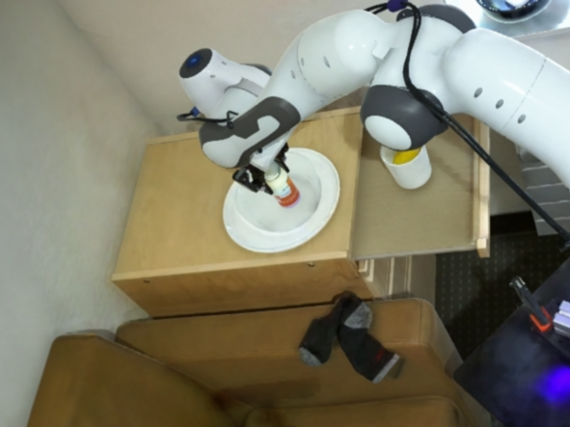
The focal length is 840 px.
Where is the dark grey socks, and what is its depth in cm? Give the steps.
Position in the image: (354, 312)
Edge pixels: (318, 317), (381, 379)
Size in the image = √((381 - 318)² + (379 - 317)²) = 88 px
Actual size ≈ 17.1 cm
Depth = focal length · actual size / size in the image = 840 · 17.1 / 88 = 163.2 cm
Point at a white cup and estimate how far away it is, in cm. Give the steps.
Position in the image: (419, 168)
Edge pixels: (386, 167), (431, 167)
Size in the image = 431 - 386 = 45 px
Actual size ≈ 9.7 cm
Depth = focal length · actual size / size in the image = 840 · 9.7 / 45 = 181.1 cm
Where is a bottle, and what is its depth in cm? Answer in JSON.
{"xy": [272, 177], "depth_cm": 165.3}
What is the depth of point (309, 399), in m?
1.851
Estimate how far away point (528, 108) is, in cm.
102.0
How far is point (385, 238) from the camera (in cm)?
171.4
